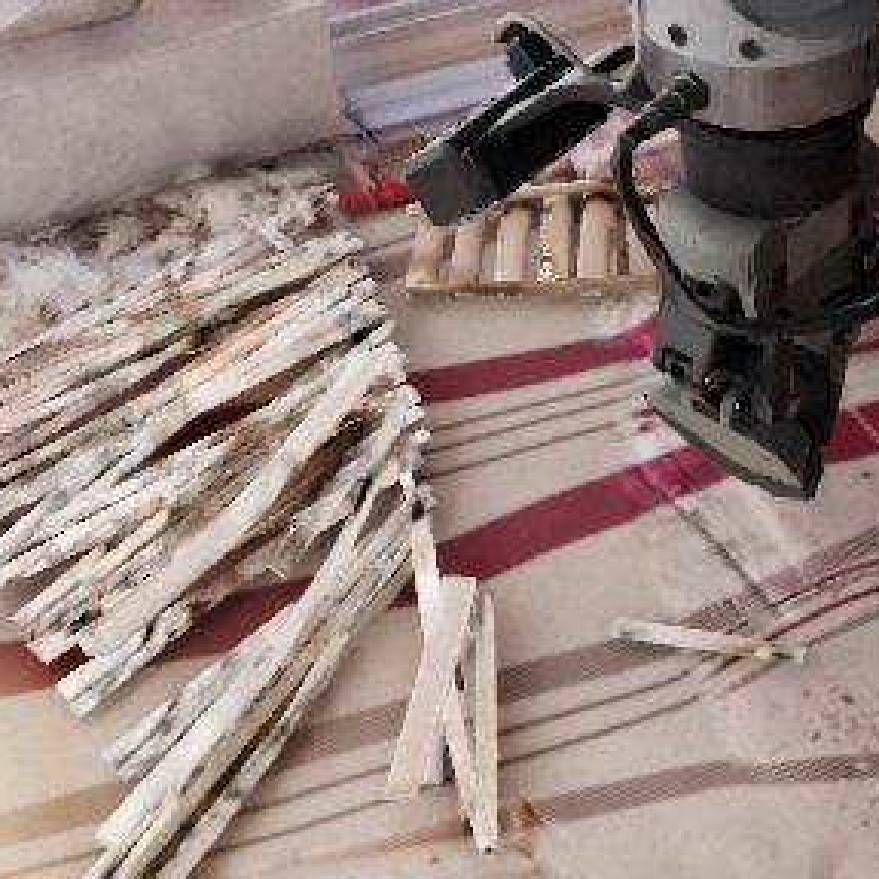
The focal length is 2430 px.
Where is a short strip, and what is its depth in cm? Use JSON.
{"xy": [648, 630], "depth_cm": 83.3}
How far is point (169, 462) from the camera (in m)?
0.891
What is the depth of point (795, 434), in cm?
78.6
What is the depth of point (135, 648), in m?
0.835
